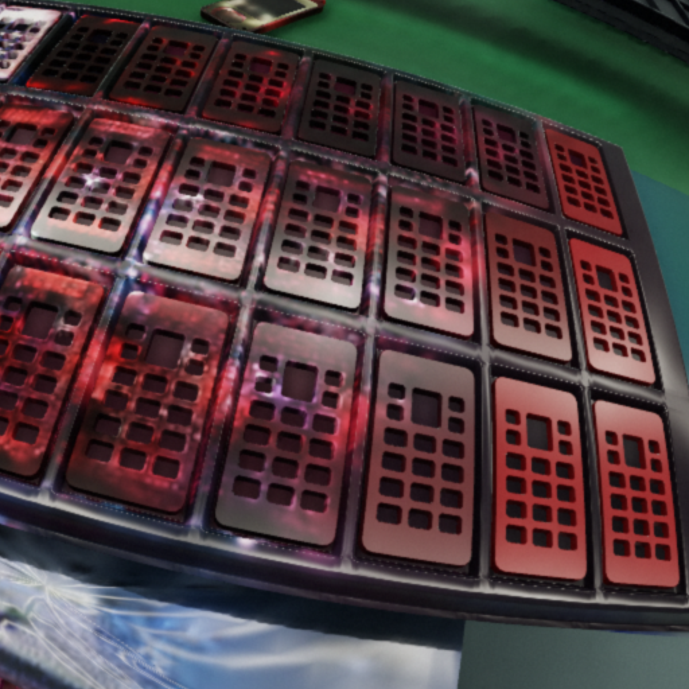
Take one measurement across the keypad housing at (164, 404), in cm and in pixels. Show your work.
Real span ≈ 5.2 cm
Edge pixels: (93, 387), (205, 415)
Apparent span = √((205 − 93)² + (415 − 387)²) = 115 px
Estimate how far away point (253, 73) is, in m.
0.422
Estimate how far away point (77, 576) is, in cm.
28.2
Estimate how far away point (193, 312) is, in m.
0.303
